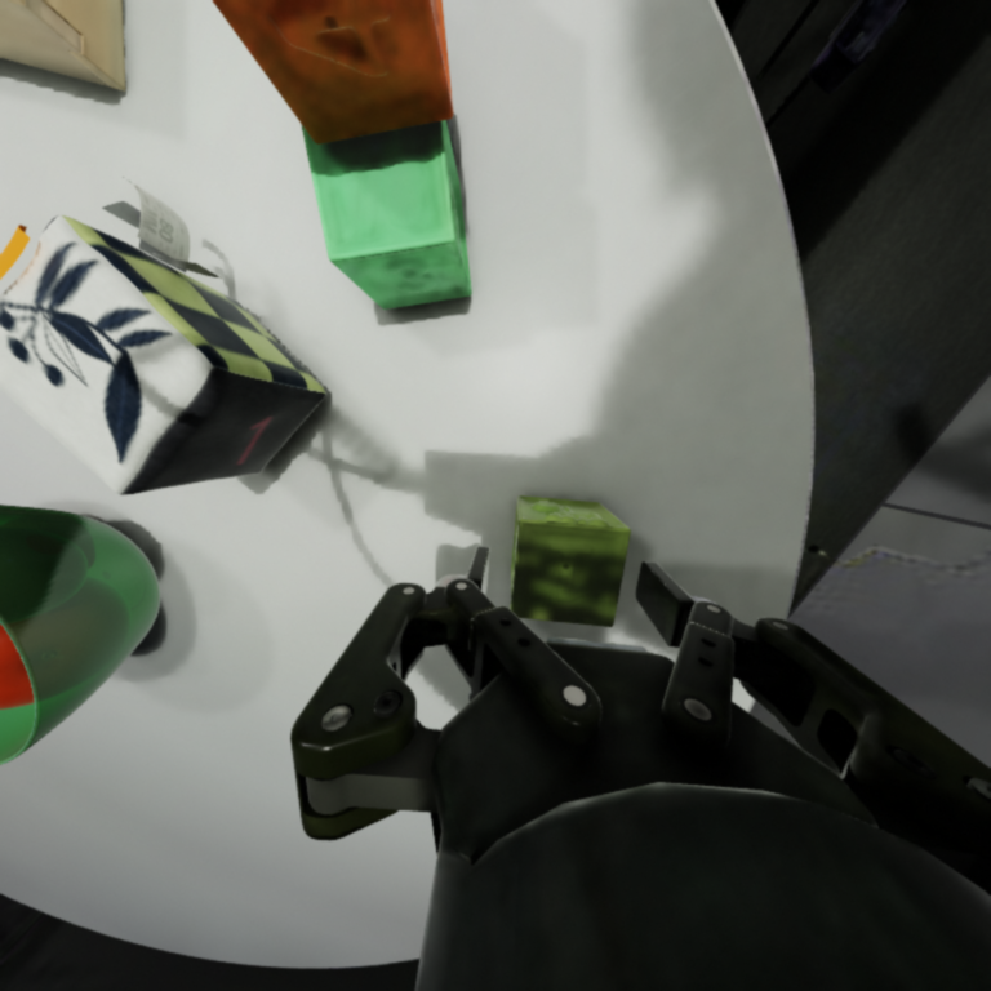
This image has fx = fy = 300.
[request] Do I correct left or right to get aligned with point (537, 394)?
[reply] left
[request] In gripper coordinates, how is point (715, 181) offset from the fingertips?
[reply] 7.4 centimetres right, then 19.5 centimetres up, then 3.7 centimetres forward
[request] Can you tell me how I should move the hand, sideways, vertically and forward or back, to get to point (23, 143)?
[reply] 30.5 centimetres left, then 22.9 centimetres up, then 3.7 centimetres forward
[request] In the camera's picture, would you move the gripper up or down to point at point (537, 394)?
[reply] up
